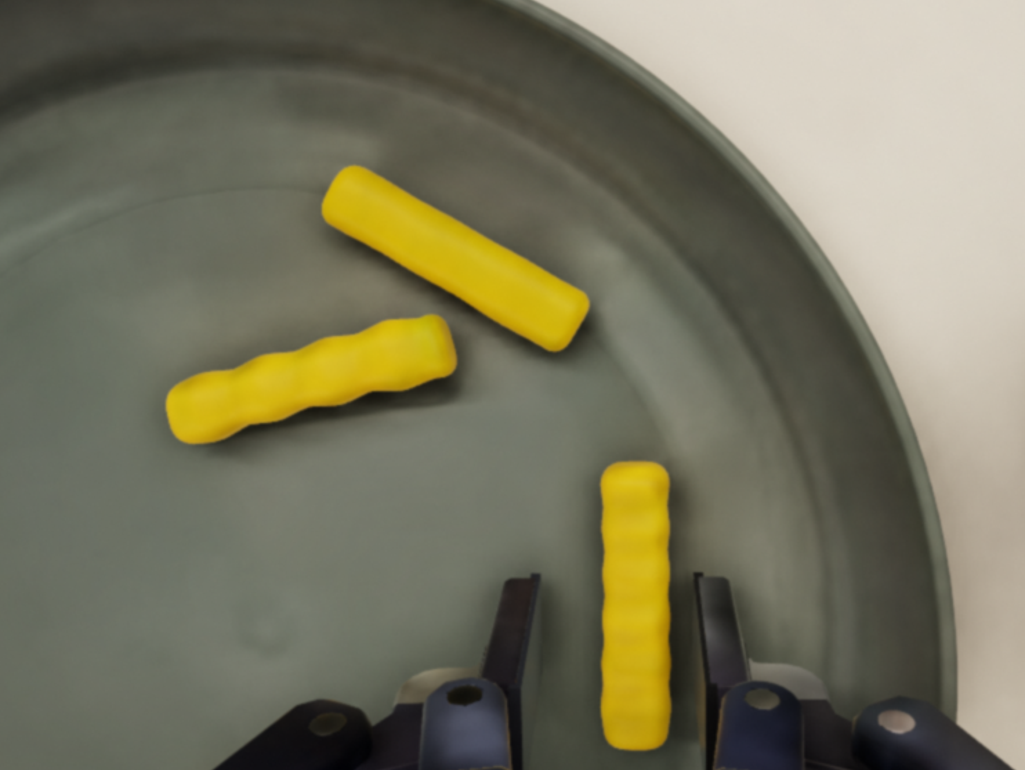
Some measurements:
Looking at this picture, how long is the yellow fry @ (636, 519)?
A: 3 centimeters
B: 5 centimeters
B: 5 centimeters
